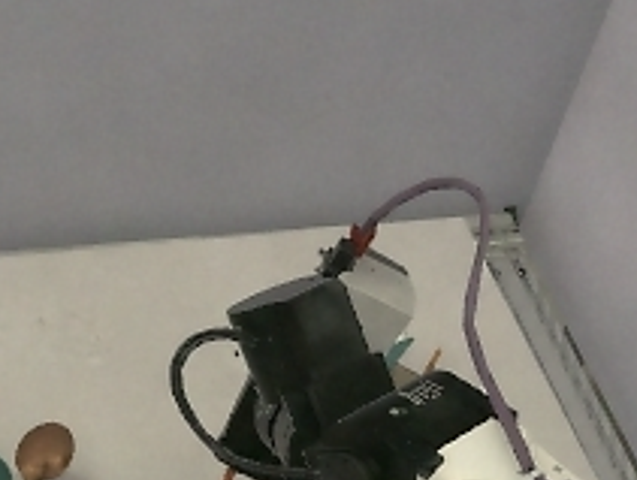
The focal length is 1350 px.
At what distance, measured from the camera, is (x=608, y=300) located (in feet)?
4.225

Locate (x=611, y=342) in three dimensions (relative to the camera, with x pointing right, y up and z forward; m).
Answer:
(0.282, -0.099, 1.288)

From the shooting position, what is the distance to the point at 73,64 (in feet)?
3.700

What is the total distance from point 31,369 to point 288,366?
0.481 m

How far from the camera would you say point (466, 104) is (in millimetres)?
1290

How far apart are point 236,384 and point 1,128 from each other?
0.294m

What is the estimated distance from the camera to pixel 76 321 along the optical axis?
1.188 m

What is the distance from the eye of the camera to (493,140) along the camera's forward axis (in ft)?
4.389

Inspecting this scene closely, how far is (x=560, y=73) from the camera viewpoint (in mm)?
1297

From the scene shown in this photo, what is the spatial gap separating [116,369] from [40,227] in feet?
0.565

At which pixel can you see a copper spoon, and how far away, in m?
(55, 448), 0.998 m

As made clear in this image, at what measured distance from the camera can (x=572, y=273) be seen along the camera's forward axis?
1.349m

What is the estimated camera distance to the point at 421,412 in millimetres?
668

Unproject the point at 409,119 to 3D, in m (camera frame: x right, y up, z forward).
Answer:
(0.086, 0.113, 1.283)
